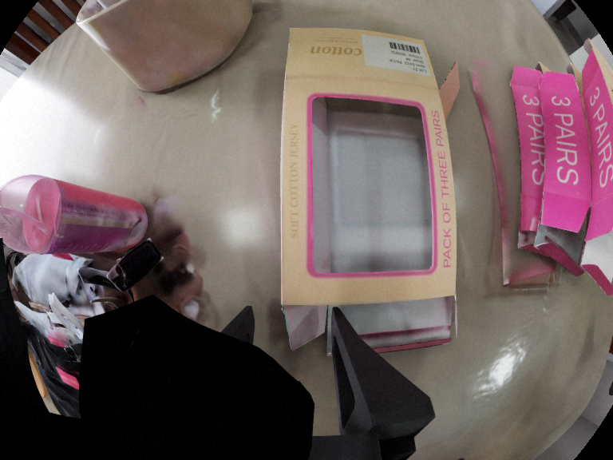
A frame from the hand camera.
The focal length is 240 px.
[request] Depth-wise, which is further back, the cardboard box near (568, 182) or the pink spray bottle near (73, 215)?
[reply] The cardboard box.
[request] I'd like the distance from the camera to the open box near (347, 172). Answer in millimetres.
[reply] 114 mm.
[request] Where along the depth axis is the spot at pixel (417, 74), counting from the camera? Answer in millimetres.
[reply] 116 mm.
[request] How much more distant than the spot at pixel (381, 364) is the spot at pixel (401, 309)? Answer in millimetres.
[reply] 76 mm.
